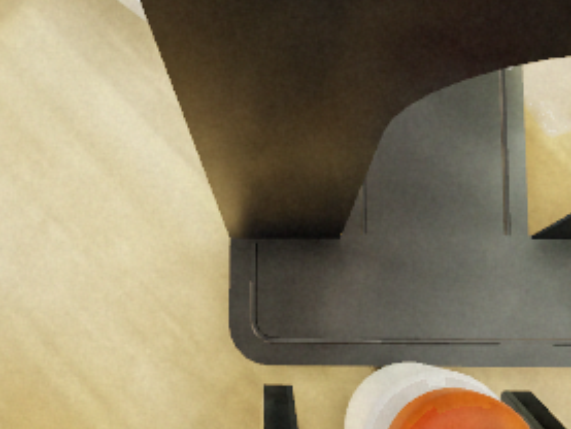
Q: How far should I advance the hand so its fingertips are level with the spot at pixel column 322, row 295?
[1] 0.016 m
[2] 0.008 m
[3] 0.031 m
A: [3] 0.031 m
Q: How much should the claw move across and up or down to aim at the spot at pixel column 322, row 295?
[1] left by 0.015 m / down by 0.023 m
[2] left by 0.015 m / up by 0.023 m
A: [2] left by 0.015 m / up by 0.023 m
